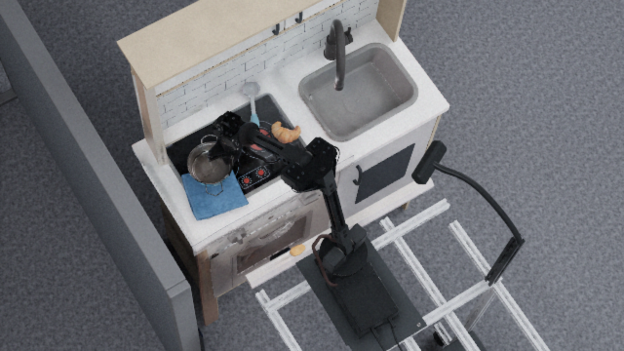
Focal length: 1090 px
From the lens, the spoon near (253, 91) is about 2.43m away.
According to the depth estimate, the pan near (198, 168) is 2.32m from the camera.
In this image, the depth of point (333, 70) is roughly 2.48m.
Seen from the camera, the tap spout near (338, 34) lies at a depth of 2.29m.
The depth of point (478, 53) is 3.24m.
